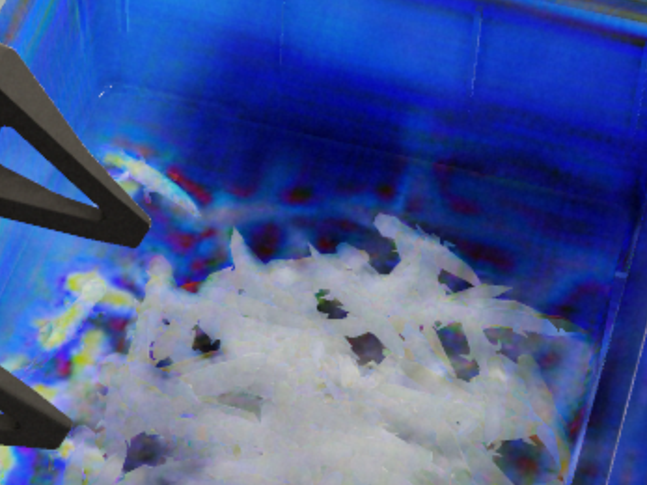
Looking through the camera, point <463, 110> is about 1.6 m away.
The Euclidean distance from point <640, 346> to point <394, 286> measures 0.2 m.
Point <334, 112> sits 1.6 m from the camera.
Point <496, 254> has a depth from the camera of 1.5 m.
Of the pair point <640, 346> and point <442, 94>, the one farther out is point <442, 94>.
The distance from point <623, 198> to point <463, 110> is 0.1 m.
